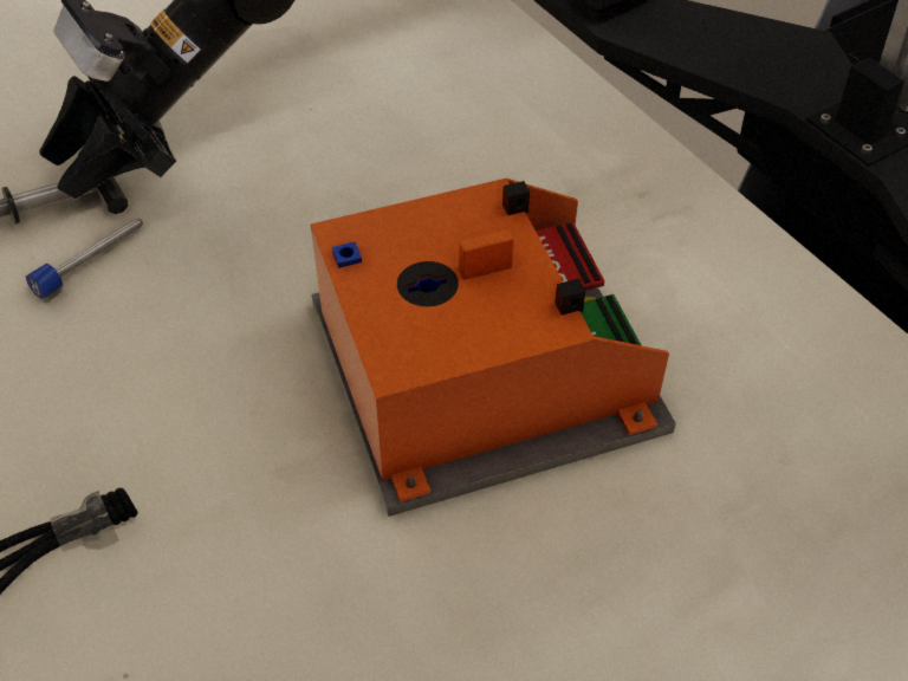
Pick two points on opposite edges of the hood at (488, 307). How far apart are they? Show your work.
Real span ~ 18.8 cm
Endpoints: (454, 190), (526, 439)
Span in pixels = sqrt((526 - 454)**2 + (439 - 190)**2) = 259 px
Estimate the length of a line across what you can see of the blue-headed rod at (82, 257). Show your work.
Real span ~ 10.8 cm
Endpoints: (30, 289), (141, 221)
Span in pixels = sqrt((141 - 30)**2 + (289 - 221)**2) = 130 px
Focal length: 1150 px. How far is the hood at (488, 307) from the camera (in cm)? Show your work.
Distance from the camera = focal length * real span / span in pixels = 1150 * 18.8 / 259 = 83.5 cm
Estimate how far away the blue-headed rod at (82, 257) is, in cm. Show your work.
Distance from the camera = focal length * real span / span in pixels = 1150 * 10.8 / 130 = 95.5 cm
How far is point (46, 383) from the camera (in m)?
0.861
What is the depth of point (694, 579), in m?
0.757
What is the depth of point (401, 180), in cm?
100.4
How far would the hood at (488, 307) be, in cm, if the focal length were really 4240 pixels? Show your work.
Distance from the camera = focal length * real span / span in pixels = 4240 * 18.8 / 259 = 307.8 cm
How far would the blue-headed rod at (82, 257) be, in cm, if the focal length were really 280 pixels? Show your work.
Distance from the camera = focal length * real span / span in pixels = 280 * 10.8 / 130 = 23.3 cm
